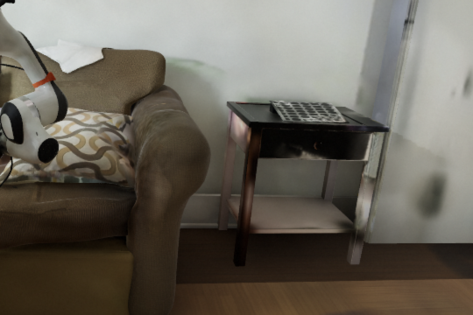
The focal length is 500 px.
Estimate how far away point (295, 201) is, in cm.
258.6
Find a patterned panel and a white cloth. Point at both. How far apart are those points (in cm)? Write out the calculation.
Patterned panel: pixel (300, 114), depth ≈ 216.8 cm
White cloth: pixel (71, 54), depth ≈ 207.8 cm
Offset across the image ≈ 99.6 cm
Depth offset = 216.8 - 207.8 = 9.0 cm
Total distance = √(offset across the image² + depth offset²) = √(99.6² + 9.0²) = 100.0 cm
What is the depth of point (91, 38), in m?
2.27
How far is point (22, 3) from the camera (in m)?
2.18
